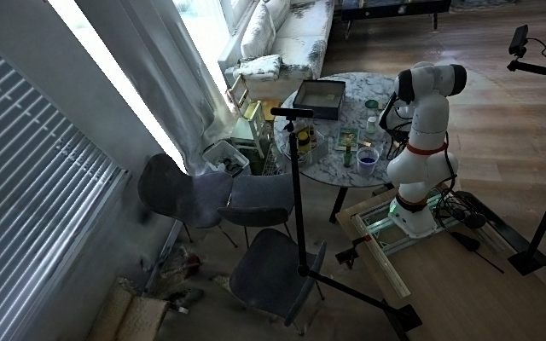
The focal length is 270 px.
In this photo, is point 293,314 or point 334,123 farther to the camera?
point 334,123

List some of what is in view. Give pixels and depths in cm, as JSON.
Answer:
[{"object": "chair", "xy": [269, 275], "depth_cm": 155.9}, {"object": "clear storage bin", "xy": [324, 151], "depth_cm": 160.9}, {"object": "open box", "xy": [309, 95], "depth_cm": 200.1}]

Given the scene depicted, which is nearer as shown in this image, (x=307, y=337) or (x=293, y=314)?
(x=293, y=314)

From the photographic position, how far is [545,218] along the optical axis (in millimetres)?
1075

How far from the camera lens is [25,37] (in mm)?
1183

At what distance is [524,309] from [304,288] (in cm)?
85.7

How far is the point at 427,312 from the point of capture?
43.34 inches

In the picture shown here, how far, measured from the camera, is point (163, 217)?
85.49 inches

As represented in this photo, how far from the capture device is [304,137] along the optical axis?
1536 millimetres

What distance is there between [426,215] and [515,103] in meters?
2.261

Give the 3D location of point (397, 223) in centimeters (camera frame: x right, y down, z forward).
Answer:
(59.6, 25.4, 127.1)

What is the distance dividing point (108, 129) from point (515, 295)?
2.192 m

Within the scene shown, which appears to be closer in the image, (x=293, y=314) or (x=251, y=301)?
(x=293, y=314)

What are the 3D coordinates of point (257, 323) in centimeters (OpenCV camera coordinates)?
(-10.9, 105.3, 183.4)

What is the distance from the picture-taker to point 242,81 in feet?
8.689

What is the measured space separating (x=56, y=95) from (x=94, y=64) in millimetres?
294

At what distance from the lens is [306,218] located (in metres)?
2.226

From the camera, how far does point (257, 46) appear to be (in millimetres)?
2794
